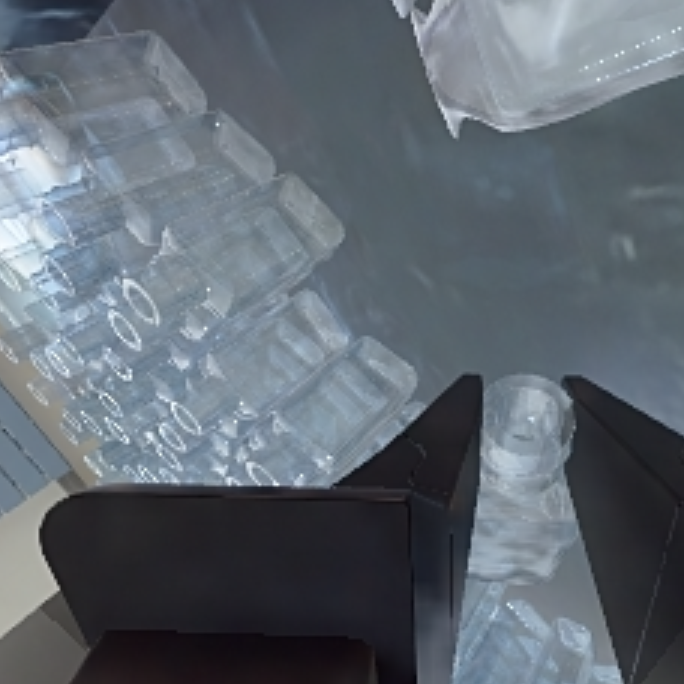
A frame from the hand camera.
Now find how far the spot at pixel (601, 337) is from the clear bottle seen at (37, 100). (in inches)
8.1
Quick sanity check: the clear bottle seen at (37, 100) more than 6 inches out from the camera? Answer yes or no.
Yes
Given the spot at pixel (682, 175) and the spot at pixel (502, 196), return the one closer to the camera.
spot at pixel (682, 175)
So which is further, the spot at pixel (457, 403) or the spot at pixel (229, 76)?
spot at pixel (229, 76)
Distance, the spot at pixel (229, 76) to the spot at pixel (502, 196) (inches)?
4.8
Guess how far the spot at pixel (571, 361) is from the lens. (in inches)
7.1
